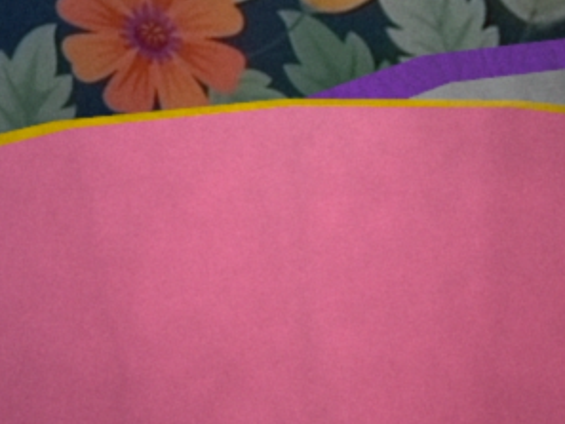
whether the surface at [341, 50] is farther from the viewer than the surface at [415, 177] Yes
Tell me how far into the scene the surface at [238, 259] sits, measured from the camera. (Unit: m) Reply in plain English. Depth: 0.116 meters.
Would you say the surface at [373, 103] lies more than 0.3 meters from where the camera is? No
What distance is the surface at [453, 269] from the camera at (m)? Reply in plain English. The depth is 0.117 meters.
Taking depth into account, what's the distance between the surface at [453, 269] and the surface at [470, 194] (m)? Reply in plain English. About 0.008 meters apart.
